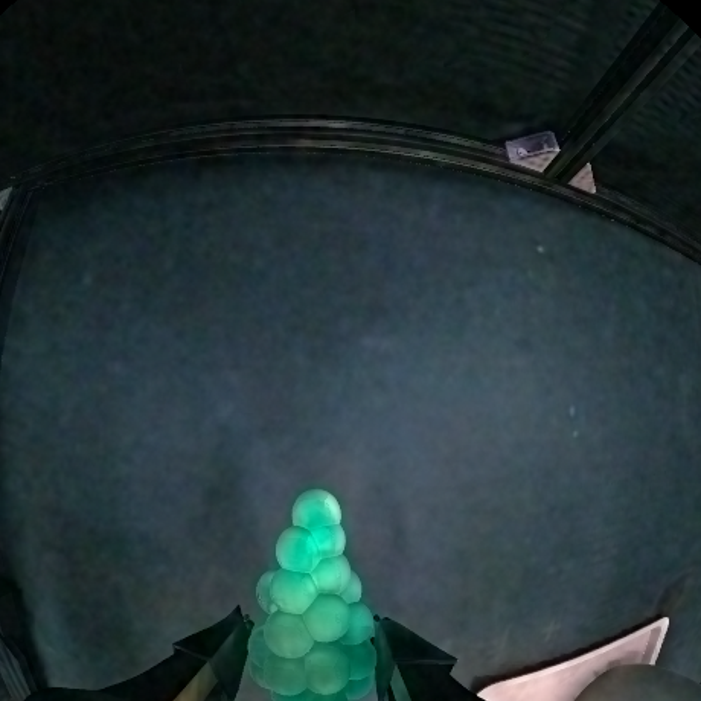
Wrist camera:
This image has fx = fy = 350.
Q1. Guess how far the green grapes at 322,619 is from the lens. Measure in centimetres.
A1. It's about 6.9 cm away.

Q2. For this image, determine the depth of the grey bin at 601,681. Measure in centimetres.
A2. 13.1 cm, roughly.

Q3. I'd like to know which is nearer the camera: the point at 61,299 or the point at 364,617.
A3. The point at 364,617 is in front.

Q4. Guess how far the point at 401,602 is from the lens. Measure in centimetres.
A4. Its depth is about 15.8 cm.

Q5. depth of the point at 46,331
Measure in centimetres.
A5. The camera is 17.4 cm from the point at 46,331.

Q6. I'd like the distance from the camera to the point at 89,256. Measure in centimetres.
A6. I'd say 18.6 cm.

Q7. please estimate depth for the point at 418,486
Measure in centimetres.
A7. Maybe 17.2 cm.

